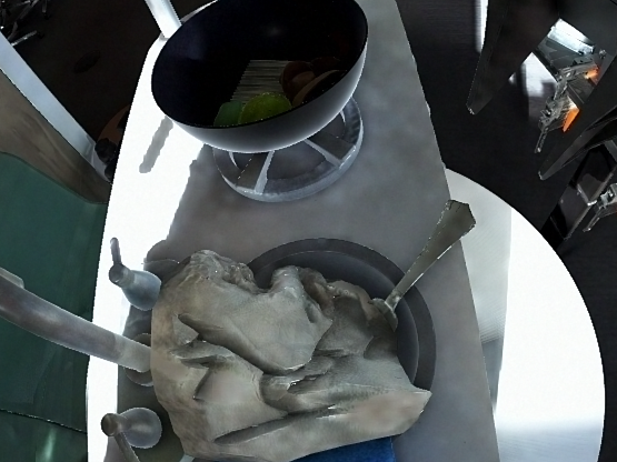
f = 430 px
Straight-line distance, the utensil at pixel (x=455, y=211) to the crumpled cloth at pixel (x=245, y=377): 0.153 meters.
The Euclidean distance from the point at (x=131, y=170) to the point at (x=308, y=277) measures 0.212 meters.
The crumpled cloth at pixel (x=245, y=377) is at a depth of 0.240 meters.
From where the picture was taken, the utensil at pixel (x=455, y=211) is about 0.232 meters away.
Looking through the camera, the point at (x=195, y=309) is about 0.253 meters away.
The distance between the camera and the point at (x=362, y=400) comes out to 0.242 meters.
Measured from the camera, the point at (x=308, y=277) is 0.315 meters away.
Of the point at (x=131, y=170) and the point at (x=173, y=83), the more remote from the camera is the point at (x=131, y=170).
